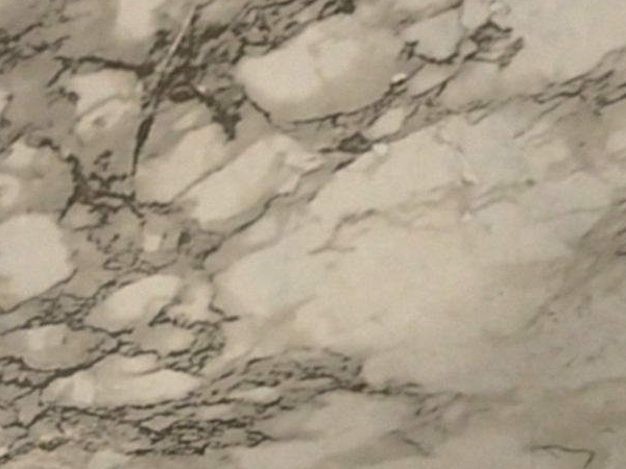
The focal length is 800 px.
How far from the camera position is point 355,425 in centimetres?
20.4

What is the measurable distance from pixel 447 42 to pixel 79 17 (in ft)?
0.306

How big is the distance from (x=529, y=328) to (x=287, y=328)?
6.2 cm

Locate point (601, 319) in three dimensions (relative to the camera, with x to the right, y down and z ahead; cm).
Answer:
(7.2, 2.1, 19.1)

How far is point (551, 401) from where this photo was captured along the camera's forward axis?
0.194 meters

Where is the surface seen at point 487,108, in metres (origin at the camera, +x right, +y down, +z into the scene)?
(0.043, -0.031, 0.198)

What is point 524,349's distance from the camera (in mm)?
195

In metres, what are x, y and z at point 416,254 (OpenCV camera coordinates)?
(0.026, 0.005, 0.202)

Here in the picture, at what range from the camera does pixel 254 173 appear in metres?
0.211

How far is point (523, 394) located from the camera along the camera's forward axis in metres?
0.195

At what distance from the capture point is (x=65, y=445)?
0.725ft

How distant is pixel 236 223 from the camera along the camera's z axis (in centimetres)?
21.2

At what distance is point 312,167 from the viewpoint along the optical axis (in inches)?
8.17

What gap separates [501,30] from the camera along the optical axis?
198 millimetres
